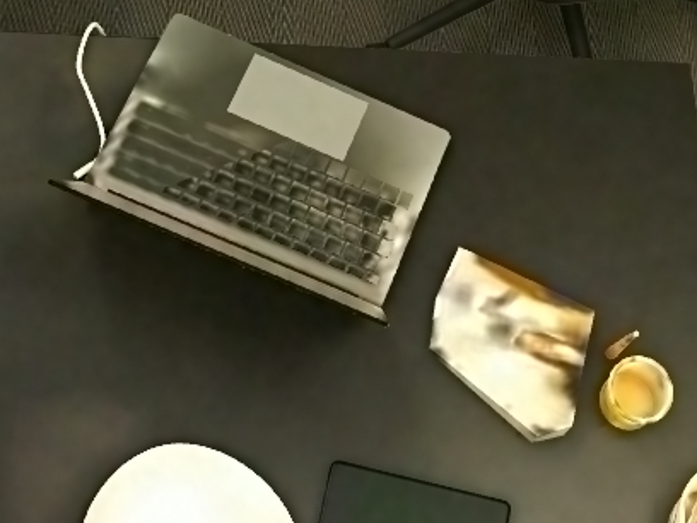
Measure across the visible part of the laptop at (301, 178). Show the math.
Actual size ≈ 30.5 cm
Opposite edges: (124, 103), (414, 226)
Size in pixels = √((414 − 124)² + (226 − 103)²) = 315 px
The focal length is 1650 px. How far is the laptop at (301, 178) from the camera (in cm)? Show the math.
Depth = focal length × actual size ÷ size in pixels = 1650 × 30.5 ÷ 315 = 159.8 cm
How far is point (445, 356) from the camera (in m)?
1.585
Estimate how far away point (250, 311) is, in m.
1.558
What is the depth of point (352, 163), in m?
1.643
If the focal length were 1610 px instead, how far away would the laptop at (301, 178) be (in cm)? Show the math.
Depth = focal length × actual size ÷ size in pixels = 1610 × 30.5 ÷ 315 = 155.9 cm
